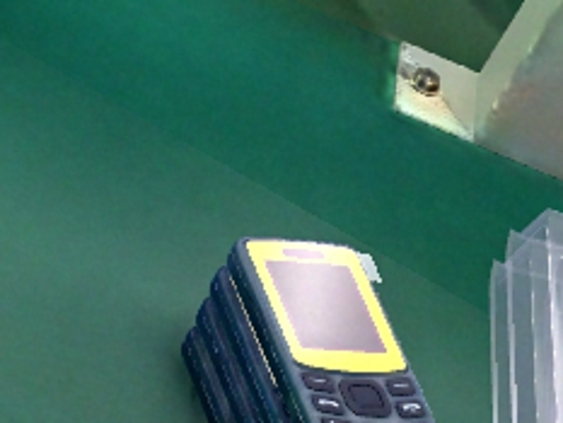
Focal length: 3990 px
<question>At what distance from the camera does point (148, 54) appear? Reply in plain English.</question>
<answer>The camera sees point (148, 54) at a depth of 4.7 ft.</answer>
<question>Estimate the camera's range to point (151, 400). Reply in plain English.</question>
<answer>The camera is separated from point (151, 400) by 4.3 ft.</answer>
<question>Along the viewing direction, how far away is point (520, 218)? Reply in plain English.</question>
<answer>From where the picture was taken, point (520, 218) is about 4.8 ft away.</answer>
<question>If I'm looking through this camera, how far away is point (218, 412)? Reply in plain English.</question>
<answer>From the lens, point (218, 412) is about 4.2 ft away.</answer>
